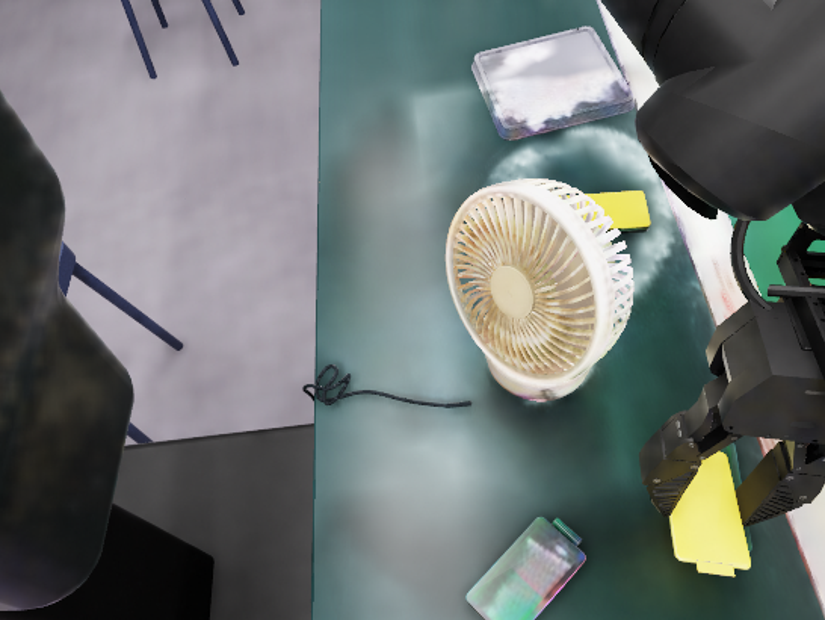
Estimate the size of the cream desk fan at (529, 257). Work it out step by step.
True size ≈ 13.8 cm
Endpoints: (488, 186), (592, 365)
Size in the image = √((592 - 488)² + (365 - 186)²) = 207 px
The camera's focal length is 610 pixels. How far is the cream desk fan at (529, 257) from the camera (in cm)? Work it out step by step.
Distance from the camera = focal length × true size / size in the image = 610 × 13.8 / 207 = 40.7 cm
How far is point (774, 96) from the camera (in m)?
0.22
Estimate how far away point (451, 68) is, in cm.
82.4
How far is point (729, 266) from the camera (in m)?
0.61
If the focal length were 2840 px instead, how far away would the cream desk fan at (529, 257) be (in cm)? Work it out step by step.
Distance from the camera = focal length × true size / size in the image = 2840 × 13.8 / 207 = 189.3 cm
